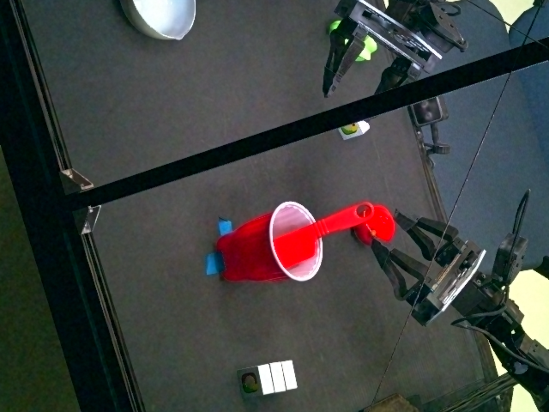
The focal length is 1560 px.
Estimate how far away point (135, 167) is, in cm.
190.5
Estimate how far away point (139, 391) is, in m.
1.80
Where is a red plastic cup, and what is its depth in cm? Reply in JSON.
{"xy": [243, 263], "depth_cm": 193.7}
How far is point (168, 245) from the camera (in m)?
1.92
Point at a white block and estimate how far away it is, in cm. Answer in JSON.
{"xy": [288, 368], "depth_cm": 198.0}
